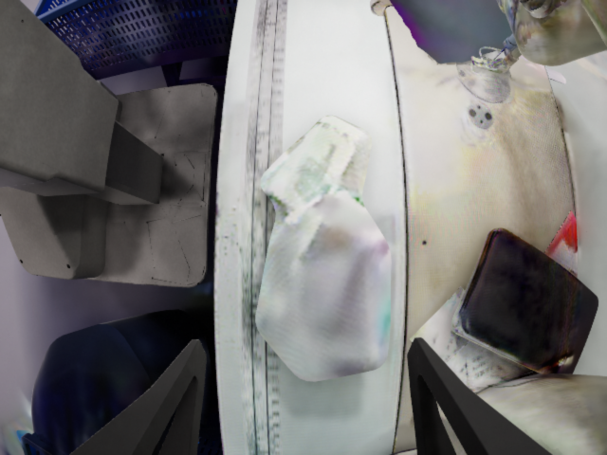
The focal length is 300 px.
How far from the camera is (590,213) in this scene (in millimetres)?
198

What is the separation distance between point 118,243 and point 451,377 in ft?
2.434

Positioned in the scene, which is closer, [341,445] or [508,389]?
[508,389]

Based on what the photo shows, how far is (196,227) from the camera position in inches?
25.38

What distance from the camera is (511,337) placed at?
17.5cm

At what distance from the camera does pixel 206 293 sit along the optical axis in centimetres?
87.3

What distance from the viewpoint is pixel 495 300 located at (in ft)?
0.584

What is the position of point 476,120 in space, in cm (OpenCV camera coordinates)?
(13.6, -8.4, 20.2)

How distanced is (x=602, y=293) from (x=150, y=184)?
768 mm

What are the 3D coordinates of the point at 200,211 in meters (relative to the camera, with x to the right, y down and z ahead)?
(-0.228, -0.035, 0.647)

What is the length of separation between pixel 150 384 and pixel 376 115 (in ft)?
1.709

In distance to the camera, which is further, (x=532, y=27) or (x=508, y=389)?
(x=508, y=389)

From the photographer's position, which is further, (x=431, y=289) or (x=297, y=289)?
(x=431, y=289)

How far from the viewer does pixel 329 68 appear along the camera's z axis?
203 millimetres

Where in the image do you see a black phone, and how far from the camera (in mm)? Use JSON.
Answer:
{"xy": [516, 319], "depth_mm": 176}

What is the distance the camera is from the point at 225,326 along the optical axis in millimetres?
186

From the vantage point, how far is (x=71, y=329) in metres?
0.849

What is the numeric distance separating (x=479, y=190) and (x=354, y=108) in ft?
0.359
